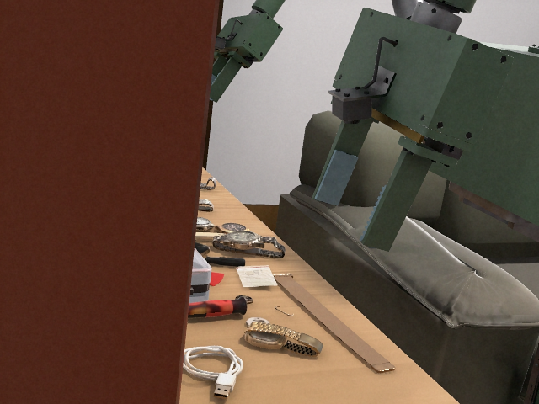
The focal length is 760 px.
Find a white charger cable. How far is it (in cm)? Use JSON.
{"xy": [227, 386], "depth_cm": 64.2}
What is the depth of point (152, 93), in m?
0.236
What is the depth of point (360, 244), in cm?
190.5
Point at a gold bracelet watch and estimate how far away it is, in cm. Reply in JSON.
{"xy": [271, 340], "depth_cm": 73.0}
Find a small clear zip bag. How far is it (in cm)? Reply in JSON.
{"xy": [252, 277], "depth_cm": 88.7}
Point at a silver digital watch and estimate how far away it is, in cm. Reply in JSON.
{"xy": [246, 242], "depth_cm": 96.0}
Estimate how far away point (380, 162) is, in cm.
200.6
